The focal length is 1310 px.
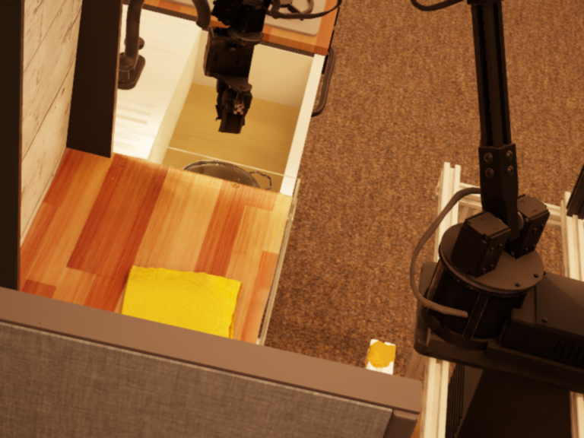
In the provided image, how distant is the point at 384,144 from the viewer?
8.246 ft

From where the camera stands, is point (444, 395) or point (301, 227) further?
point (301, 227)

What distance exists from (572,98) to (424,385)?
1.676m

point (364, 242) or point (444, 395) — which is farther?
point (364, 242)

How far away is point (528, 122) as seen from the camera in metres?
2.682

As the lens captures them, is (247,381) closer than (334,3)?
Yes

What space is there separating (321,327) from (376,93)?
736 millimetres

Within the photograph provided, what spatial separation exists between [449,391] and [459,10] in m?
1.564

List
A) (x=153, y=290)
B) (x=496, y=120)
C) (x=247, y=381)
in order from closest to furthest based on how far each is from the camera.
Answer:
1. (x=247, y=381)
2. (x=496, y=120)
3. (x=153, y=290)

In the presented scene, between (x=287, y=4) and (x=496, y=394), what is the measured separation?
0.602 m

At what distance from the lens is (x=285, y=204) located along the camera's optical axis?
140.4 cm

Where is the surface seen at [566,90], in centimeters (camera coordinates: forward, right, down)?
(282.0, 58.8, -27.6)

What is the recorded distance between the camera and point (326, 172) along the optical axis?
2399 millimetres

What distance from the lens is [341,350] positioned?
203.0 centimetres

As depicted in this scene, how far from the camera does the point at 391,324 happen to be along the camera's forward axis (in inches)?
82.78

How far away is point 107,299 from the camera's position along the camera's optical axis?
4.040 feet

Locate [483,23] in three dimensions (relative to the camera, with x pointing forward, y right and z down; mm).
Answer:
(1154, 168, -171)

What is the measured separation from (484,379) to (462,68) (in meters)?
1.461

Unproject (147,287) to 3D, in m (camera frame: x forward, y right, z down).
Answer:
(1.247, -0.137, 0.065)

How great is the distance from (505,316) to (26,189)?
1.513 ft

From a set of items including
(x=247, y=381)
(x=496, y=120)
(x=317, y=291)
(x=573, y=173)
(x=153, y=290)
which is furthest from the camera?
(x=573, y=173)

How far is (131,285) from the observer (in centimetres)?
124.3

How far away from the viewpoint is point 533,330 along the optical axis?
121.0 cm
